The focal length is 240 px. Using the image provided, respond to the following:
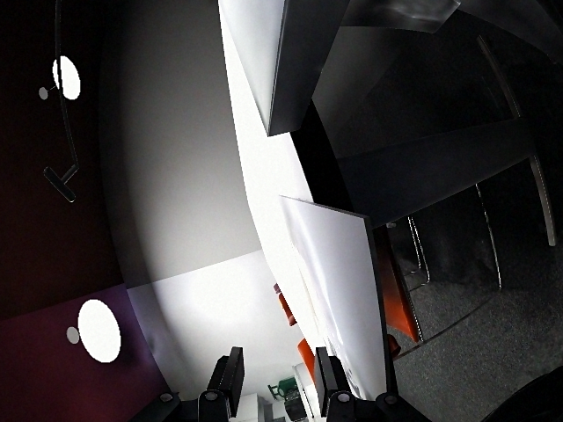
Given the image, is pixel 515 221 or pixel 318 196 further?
pixel 515 221

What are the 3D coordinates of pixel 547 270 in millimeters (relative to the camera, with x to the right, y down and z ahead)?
(822, 183, 408)

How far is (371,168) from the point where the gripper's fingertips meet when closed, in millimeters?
220

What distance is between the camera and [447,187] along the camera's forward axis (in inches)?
10.77

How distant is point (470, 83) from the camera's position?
0.545m

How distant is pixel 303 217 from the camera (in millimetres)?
194

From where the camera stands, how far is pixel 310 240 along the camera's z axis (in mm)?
194

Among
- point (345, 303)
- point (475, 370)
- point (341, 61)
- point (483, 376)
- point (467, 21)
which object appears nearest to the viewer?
point (345, 303)

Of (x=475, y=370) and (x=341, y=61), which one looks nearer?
(x=475, y=370)

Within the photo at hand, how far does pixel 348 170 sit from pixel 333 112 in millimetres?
1525

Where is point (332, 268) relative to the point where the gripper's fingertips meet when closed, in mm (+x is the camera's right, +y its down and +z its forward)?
(35, -50, 32)

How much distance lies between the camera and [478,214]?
0.696 meters

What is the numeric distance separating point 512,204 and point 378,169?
0.683 m

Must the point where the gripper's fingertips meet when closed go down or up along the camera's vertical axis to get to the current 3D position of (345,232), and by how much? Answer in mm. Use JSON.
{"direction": "up", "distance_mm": 78}

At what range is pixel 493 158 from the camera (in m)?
0.294

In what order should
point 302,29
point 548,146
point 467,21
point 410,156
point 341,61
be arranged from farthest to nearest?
point 341,61 > point 467,21 > point 548,146 > point 410,156 > point 302,29

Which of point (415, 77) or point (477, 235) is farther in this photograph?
point (415, 77)

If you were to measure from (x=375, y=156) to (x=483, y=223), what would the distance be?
763 mm

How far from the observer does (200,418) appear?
65mm

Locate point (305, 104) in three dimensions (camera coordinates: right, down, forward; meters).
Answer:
(0.012, -0.054, 0.114)

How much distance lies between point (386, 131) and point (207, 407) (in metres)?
1.280

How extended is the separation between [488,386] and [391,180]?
1.295m

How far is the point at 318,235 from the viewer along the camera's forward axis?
6.60 inches

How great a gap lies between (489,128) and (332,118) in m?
1.450

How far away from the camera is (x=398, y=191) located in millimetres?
263

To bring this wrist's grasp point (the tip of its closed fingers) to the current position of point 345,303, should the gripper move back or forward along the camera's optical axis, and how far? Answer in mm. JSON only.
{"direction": "forward", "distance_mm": 24}

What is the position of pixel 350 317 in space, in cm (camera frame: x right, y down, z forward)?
(4.5, 7.0, 14.6)
